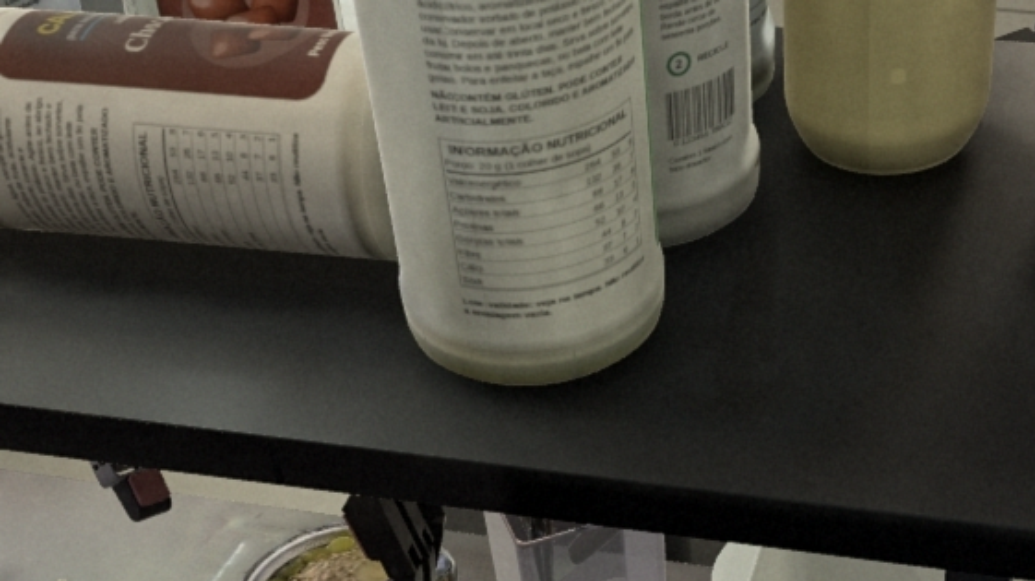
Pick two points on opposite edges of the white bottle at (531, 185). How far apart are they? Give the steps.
True span ≈ 7.7 cm
Edge pixels: (387, 197), (654, 175)
Apparent span = √((654 - 387)² + (197 - 175)²) = 268 px
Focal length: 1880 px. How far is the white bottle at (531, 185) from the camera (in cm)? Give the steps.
Depth = focal length × true span / apparent span = 1880 × 7.7 / 268 = 54.0 cm
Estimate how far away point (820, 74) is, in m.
0.622
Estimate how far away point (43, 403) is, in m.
0.569
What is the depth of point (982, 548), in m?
0.516
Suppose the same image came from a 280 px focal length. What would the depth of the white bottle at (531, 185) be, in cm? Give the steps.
Depth = focal length × true span / apparent span = 280 × 7.7 / 268 = 8.0 cm
